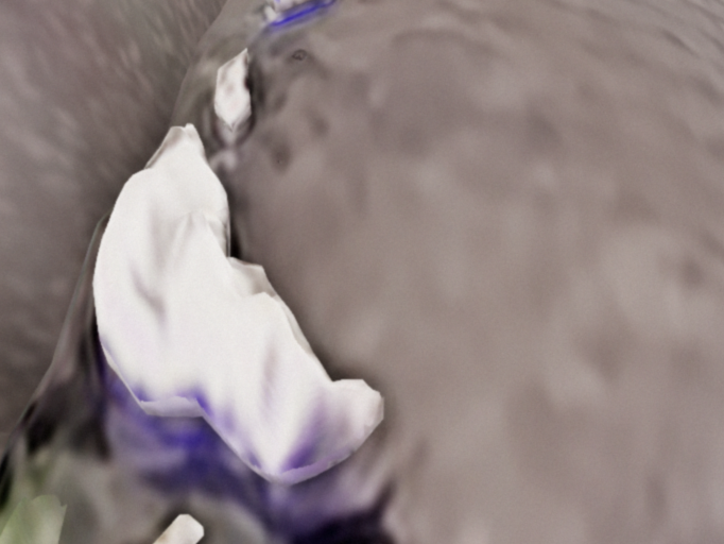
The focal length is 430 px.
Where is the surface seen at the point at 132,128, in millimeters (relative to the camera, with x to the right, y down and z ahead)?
(-80, -54, 132)

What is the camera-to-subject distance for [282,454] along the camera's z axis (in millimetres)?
102

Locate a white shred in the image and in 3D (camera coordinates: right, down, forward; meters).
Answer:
(231, 84), at (-0.049, -0.075, 0.152)

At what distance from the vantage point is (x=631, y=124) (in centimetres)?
14.2

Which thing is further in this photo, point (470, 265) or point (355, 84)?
point (355, 84)

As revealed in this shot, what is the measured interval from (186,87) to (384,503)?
0.171 metres

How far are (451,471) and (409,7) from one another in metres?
0.188

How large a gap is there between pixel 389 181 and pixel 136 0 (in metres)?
0.115

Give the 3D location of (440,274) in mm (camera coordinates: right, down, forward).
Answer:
(24, 1, 132)

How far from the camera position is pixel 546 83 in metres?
0.153

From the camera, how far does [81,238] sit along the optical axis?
0.382 ft

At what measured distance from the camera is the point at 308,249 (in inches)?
5.41

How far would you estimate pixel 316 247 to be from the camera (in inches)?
5.42

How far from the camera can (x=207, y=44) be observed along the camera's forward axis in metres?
0.166

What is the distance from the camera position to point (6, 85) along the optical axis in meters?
0.077

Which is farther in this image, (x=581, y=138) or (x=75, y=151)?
(x=581, y=138)

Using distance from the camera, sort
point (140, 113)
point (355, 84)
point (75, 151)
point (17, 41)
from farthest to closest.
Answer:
1. point (355, 84)
2. point (140, 113)
3. point (75, 151)
4. point (17, 41)

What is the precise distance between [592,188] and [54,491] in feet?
0.632
